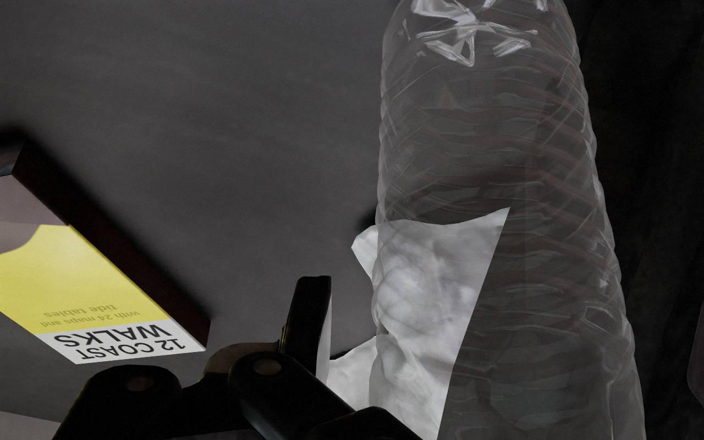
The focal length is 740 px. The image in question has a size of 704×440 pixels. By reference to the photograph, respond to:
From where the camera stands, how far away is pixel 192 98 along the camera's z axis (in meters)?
0.29

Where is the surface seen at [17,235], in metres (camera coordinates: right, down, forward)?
(-0.154, 0.007, 0.341)

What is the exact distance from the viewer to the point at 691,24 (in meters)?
0.24

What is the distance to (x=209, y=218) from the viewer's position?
35.8 centimetres

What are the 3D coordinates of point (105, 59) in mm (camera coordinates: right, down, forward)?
(-91, -60, 275)

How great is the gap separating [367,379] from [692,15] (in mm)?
305

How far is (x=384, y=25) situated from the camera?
255mm

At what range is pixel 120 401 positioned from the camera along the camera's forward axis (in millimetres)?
105

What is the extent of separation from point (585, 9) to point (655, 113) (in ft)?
0.13

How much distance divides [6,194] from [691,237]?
26.5cm

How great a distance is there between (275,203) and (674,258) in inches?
7.21

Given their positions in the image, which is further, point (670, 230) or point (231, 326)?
point (231, 326)

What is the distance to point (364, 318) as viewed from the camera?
435mm

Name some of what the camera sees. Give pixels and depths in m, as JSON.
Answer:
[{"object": "book", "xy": [106, 276], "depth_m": 0.369}]

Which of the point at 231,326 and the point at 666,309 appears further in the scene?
the point at 231,326

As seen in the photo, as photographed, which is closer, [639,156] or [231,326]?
[639,156]

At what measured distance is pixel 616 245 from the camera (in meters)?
0.23

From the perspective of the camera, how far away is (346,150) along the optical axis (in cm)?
31.1
